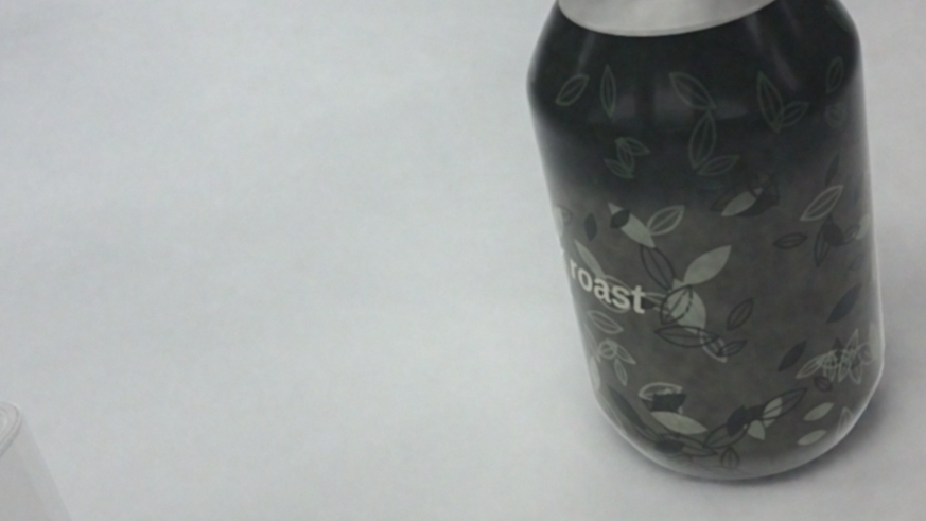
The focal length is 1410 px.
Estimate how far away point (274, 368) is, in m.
0.364
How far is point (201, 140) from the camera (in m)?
0.479
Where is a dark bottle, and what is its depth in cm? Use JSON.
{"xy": [688, 121], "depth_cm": 24.7}
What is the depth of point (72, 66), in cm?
55.4
